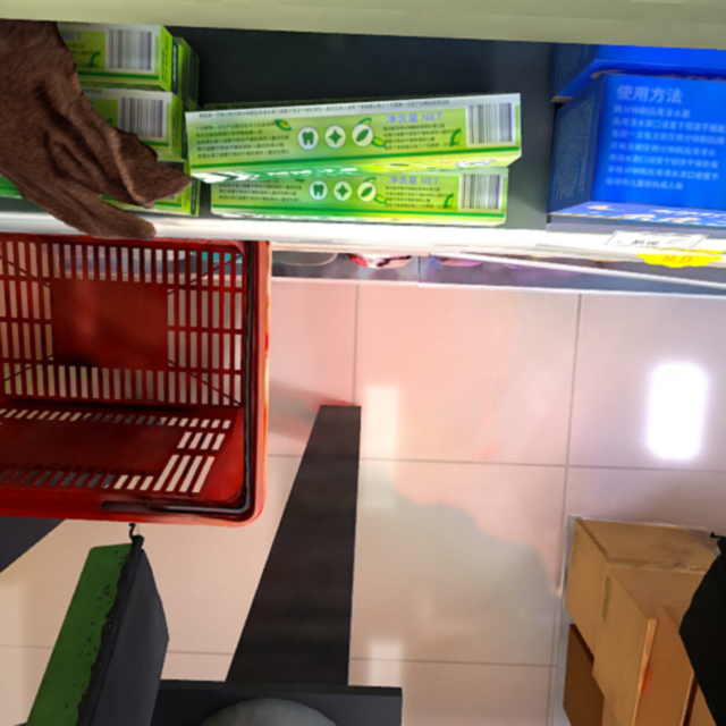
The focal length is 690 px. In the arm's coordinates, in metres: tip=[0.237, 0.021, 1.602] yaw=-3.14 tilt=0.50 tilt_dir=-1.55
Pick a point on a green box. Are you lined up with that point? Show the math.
Green box: pixel (303, 196)
Going straight down, the gripper lands at: (372, 283)
Gap right in the image ≈ -0.051 m
Gap up in the image ≈ 0.087 m
Image right, in the arm's axes = (cos(yaw), sin(yaw)) = (cos(-3.14), sin(-3.14)) = (-1.000, -0.002)
Image up, in the arm's axes = (-sin(yaw), cos(yaw)) = (0.002, -1.000)
Move = gap right · image right + gap up · image up = -0.051 · (-1.000, -0.002) + 0.087 · (0.002, -1.000) = (0.051, -0.087) m
New position = tip + move = (0.237, 0.021) + (0.051, -0.087) = (0.288, -0.066) m
Distance to move = √(0.051² + (-0.087)²) = 0.101 m
Lined up (within 0.02 m)? 0.101 ≥ 0.02, so no
